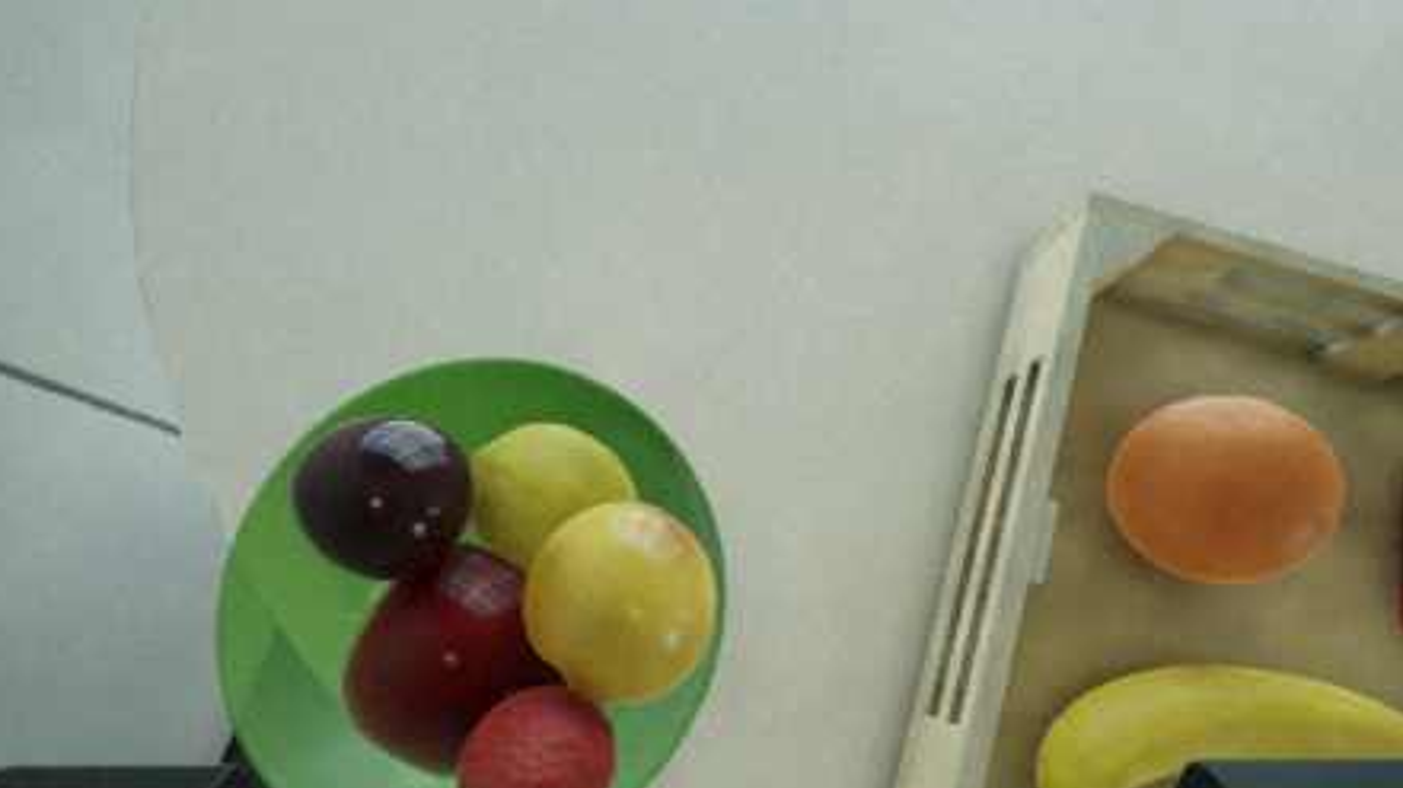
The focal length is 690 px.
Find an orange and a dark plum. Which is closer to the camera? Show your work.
Orange: pixel (1248, 502), depth ≈ 23.6 cm
Dark plum: pixel (358, 489), depth ≈ 19.4 cm
Comparison: 19.4 < 23.6
Closer: dark plum
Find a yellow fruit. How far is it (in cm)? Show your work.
Location: (623, 610)
Edge pixels: (553, 533), (691, 671)
Apparent span = √((691 - 553)² + (671 - 533)²) = 195 px
Real span ≈ 5.7 cm
Distance = focal length · real span / apparent span = 690 · 5.7 / 195 = 20.2 cm
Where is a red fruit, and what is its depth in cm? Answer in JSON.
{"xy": [534, 754], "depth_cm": 18.0}
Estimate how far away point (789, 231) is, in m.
0.33
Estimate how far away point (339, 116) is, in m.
0.33
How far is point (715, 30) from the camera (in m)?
0.35
